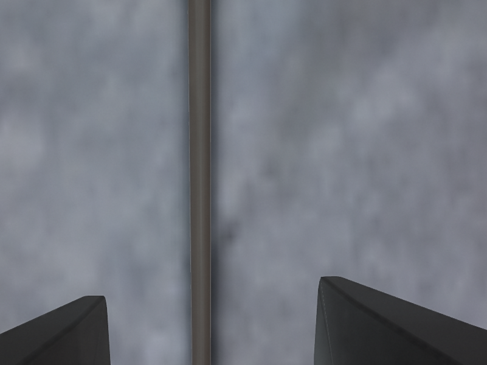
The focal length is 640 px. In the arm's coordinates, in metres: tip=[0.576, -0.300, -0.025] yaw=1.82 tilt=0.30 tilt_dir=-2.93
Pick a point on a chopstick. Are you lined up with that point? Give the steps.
Chopstick: at (202, 146)
Going straight down, the gripper lands at: (208, 251)
Gap right in the image ~ -0.001 m
Gap up in the image ~ 0.025 m
Image right, in the arm's axes = (cos(yaw), sin(yaw)) = (cos(1.82), sin(1.82)) = (-0.247, 0.969)
Image up, in the arm's axes = (-sin(yaw), cos(yaw)) = (-0.969, -0.247)
Move = gap right * image right + gap up * image up = -0.001 * (-0.247, 0.969) + 0.025 * (-0.969, -0.247) = (-0.024, -0.007) m
New position = tip + move = (0.576, -0.300) + (-0.024, -0.007) = (0.552, -0.307) m
Length of the move = sqrt((-0.024)**2 + (-0.007)**2) = 0.025 m
Lined up (within 0.02 m)? 0.025 >= 0.02, so no
